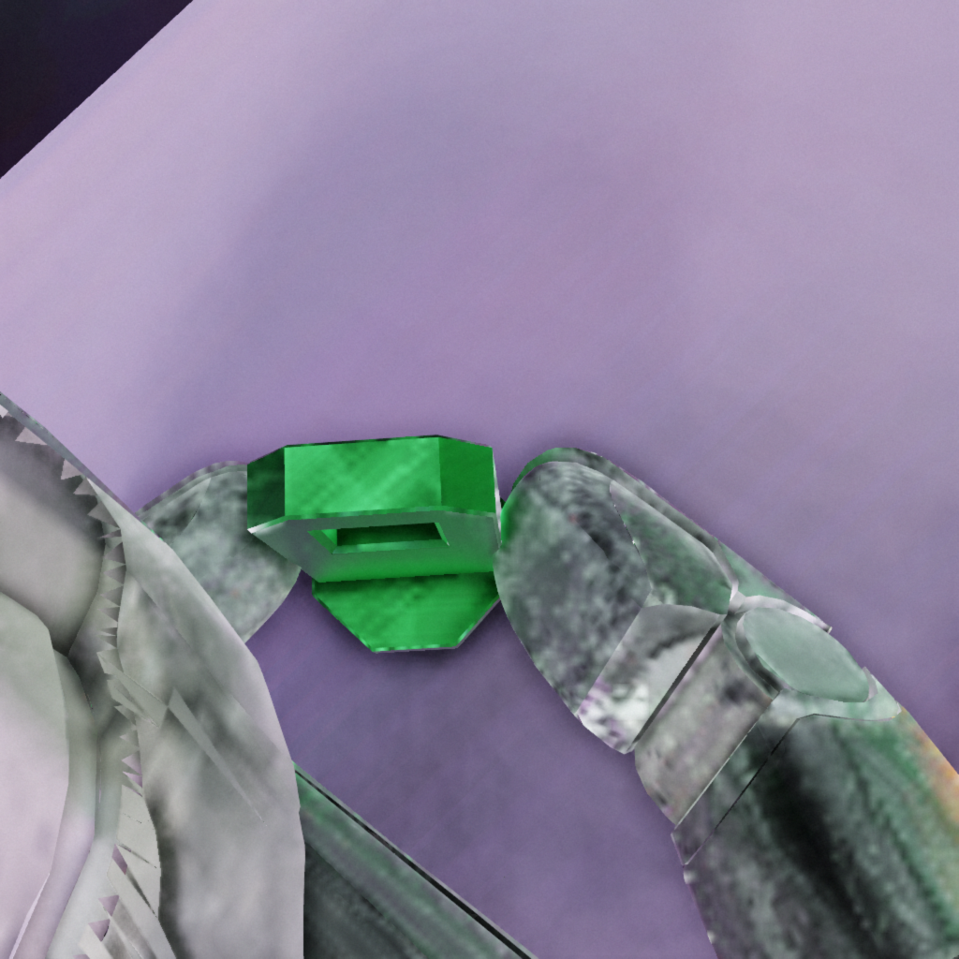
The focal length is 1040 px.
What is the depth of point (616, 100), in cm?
14.0
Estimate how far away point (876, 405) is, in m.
0.129
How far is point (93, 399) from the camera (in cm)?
13.4
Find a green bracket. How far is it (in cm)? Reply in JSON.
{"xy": [390, 583], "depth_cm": 10.9}
